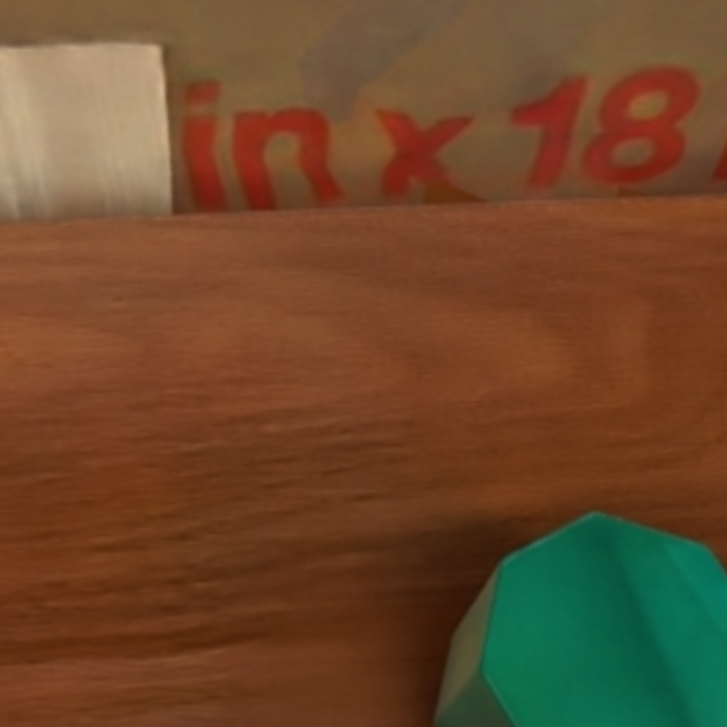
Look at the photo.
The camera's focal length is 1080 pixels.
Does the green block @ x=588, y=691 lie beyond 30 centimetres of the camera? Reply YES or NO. NO
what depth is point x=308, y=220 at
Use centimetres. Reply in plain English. The distance between the lens and point x=308, y=220 is 22.9 centimetres.
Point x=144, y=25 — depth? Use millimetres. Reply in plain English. From the lens, point x=144, y=25 is about 212 millimetres away.
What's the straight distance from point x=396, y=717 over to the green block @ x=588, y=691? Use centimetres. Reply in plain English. The actual distance between point x=396, y=717 and the green block @ x=588, y=691 is close to 4.5 centimetres.
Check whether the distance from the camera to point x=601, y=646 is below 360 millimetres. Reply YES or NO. YES
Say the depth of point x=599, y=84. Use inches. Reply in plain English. Point x=599, y=84 has a depth from the camera of 9.4 inches.
